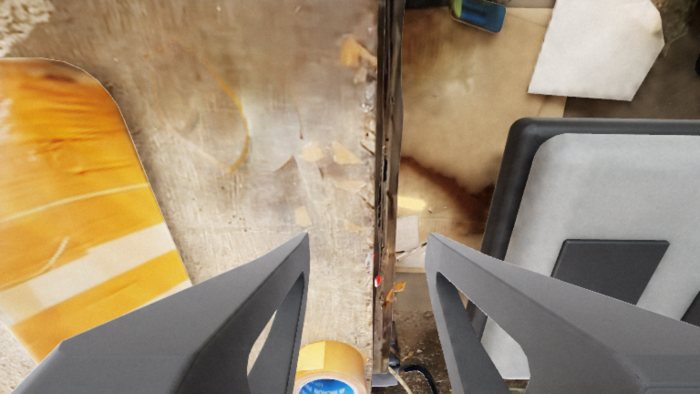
Q: Where does pixel <111, 297> sit relative to the end effector, in its frame, along all three axes? In cm, please. Roughly is fine.
A: left by 23 cm; down by 15 cm; forward by 13 cm
Q: How far must the end effector move forward until its tips are level with pixel <62, 222>? In cm, please. Roughly is fine.
A: 13 cm
Q: How far in front of the tool tip does pixel <48, 148> sit along the approach axis, ignoring sideways offset? In cm, please. Roughly is fine.
A: 14 cm
Q: is pixel <48, 148> left of the jaws
A: yes
